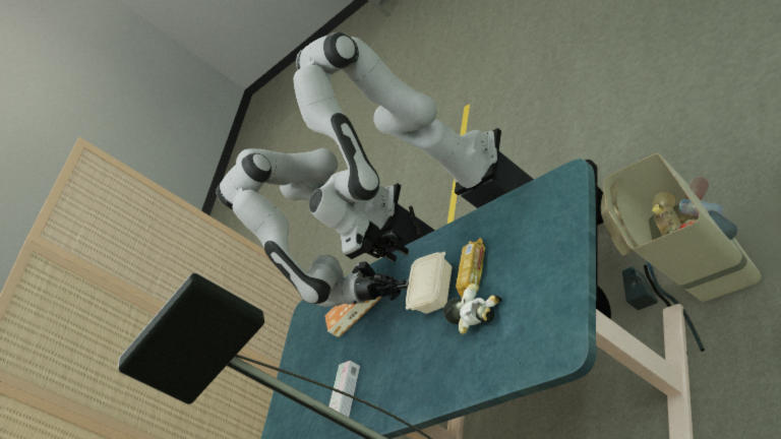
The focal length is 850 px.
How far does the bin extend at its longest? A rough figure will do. 51 cm.
